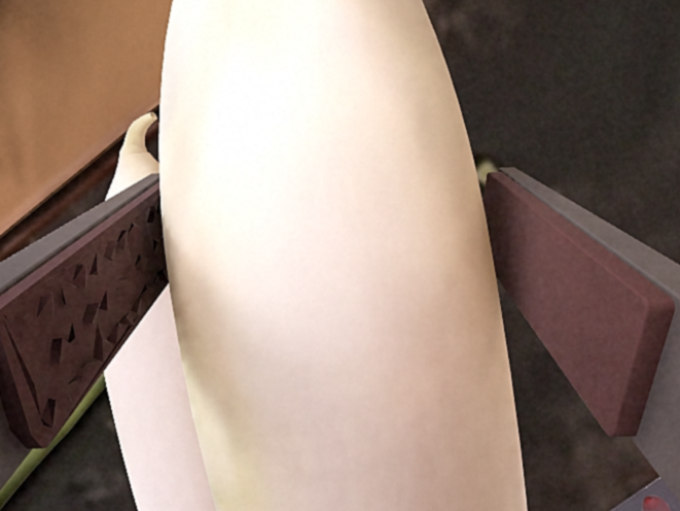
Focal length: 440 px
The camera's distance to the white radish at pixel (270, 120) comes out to 6 centimetres.
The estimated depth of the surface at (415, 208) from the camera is 7 centimetres.
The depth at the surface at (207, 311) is 7 centimetres.
